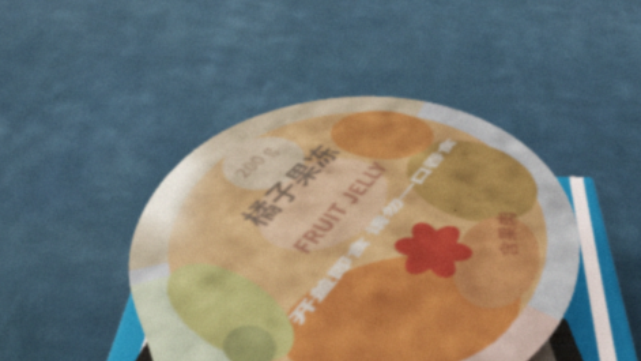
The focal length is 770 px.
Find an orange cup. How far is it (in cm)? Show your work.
Location: (365, 299)
Edge pixels: (129, 267), (578, 267)
Size in the image = 578 - 129 = 449 px
Real size: about 8.6 cm
Depth = focal length * real size / size in the image = 770 * 8.6 / 449 = 14.7 cm
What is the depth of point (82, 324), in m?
0.267
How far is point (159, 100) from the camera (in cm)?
36.3
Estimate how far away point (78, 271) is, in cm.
28.4
